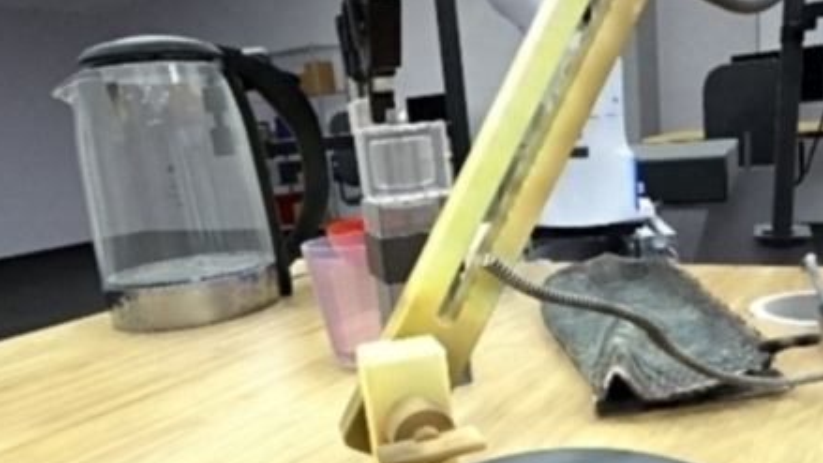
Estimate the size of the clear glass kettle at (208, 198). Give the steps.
Physical size ≈ 24.4 cm
Opposite edges: (166, 35), (240, 318)
Size in the image = √((240 - 166)² + (318 - 35)²) = 293 px
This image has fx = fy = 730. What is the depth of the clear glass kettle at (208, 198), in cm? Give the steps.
Distance from the camera = focal length × physical size / size in the image = 730 × 24.4 / 293 = 60.8 cm
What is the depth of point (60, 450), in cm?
39.7
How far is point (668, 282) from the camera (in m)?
0.524
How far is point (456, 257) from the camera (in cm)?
22.2
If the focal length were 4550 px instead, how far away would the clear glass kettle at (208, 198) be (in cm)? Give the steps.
Distance from the camera = focal length × physical size / size in the image = 4550 × 24.4 / 293 = 378.9 cm
